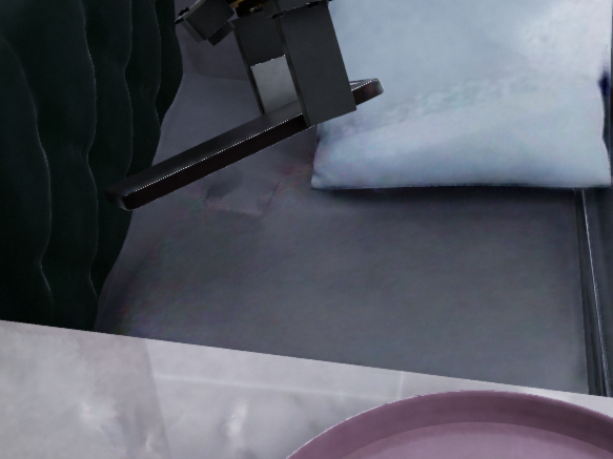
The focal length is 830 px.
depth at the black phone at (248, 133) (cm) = 46.1
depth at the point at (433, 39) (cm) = 106.8
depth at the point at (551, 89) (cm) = 106.8
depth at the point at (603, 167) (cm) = 108.4
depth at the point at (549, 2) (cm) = 108.2
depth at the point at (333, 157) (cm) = 107.3
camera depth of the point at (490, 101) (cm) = 106.0
